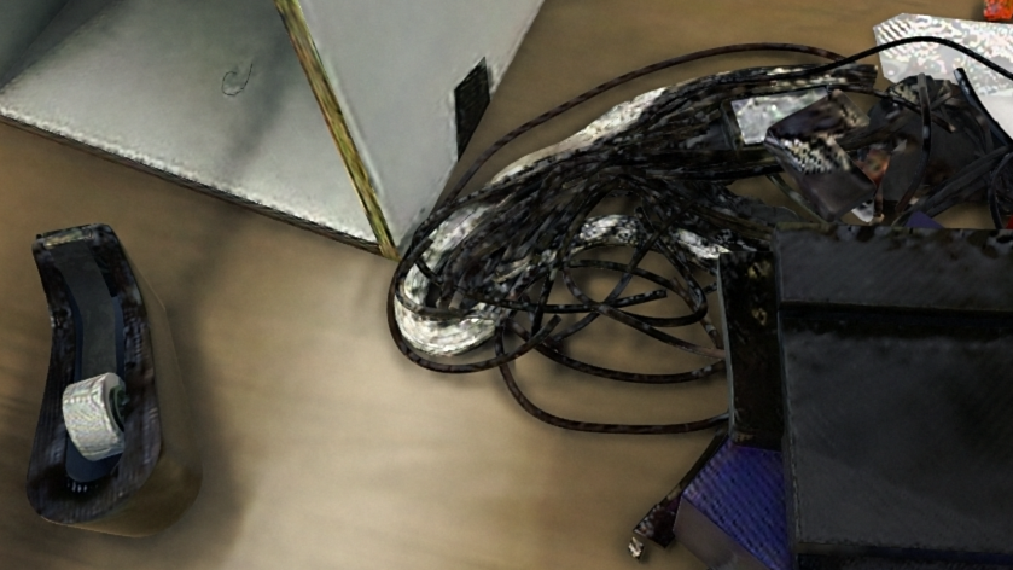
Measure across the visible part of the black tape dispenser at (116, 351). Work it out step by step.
Real size ≈ 15.3 cm
Endpoints: (112, 533), (120, 240)
Apparent size = √((120 − 112)² + (533 − 240)²) = 293 px
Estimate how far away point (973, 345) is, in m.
0.381
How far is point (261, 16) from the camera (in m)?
0.606
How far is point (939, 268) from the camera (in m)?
0.398
